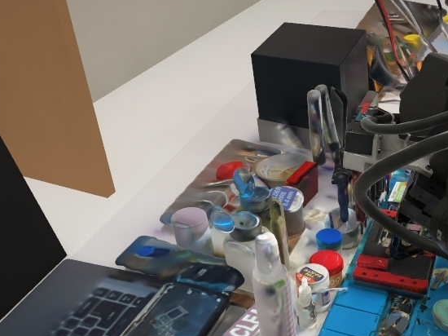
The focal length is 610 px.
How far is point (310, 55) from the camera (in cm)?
93.1
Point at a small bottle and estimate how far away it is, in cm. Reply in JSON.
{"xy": [305, 304], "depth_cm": 64.5}
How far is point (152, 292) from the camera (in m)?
0.740
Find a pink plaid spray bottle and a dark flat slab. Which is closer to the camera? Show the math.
Pink plaid spray bottle: at (275, 307), depth ≈ 55.3 cm
Dark flat slab: at (179, 258), depth ≈ 75.3 cm
Compare the depths: 55.3 < 75.3
Closer: pink plaid spray bottle
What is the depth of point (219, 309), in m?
0.674
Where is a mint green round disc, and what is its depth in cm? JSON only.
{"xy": [445, 315], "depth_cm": 62.0}
